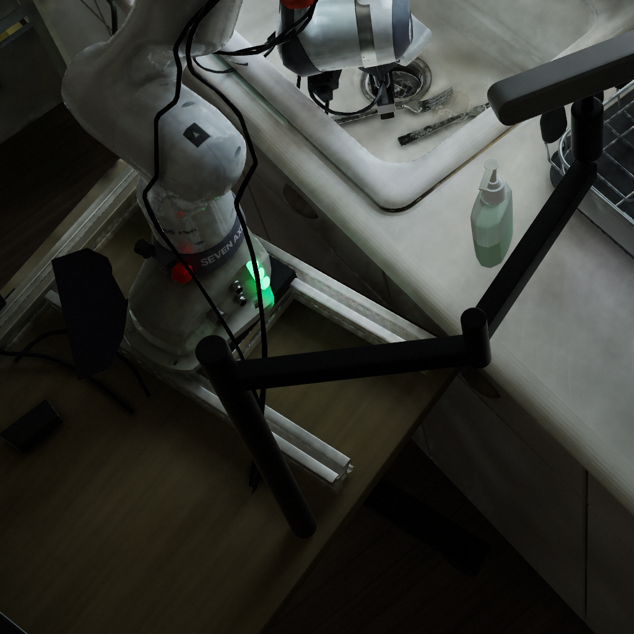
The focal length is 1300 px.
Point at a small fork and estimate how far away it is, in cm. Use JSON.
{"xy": [439, 125], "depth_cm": 201.3}
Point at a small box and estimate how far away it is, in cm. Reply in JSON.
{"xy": [22, 434], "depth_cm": 174.0}
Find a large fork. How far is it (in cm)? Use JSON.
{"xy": [418, 106], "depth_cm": 205.3}
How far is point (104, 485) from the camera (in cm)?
170.8
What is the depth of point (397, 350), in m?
1.24
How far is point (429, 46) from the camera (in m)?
2.11
